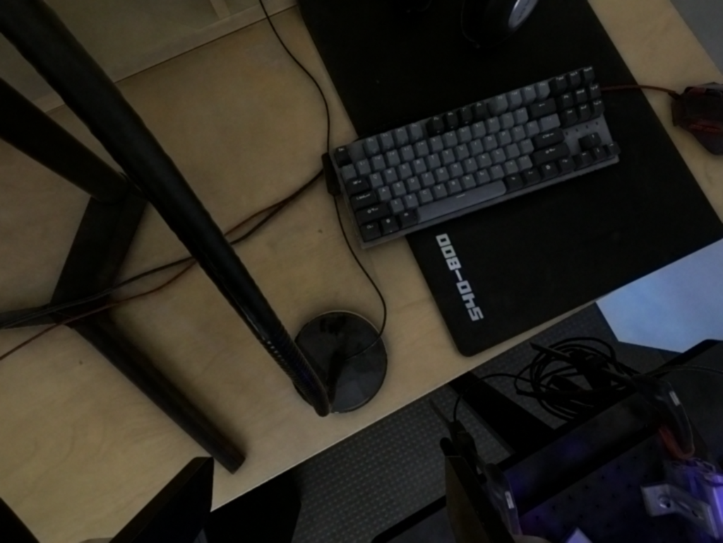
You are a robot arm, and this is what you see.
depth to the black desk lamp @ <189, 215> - 0.04 m
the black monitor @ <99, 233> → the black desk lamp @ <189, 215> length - 0.38 m
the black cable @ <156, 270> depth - 0.29 m
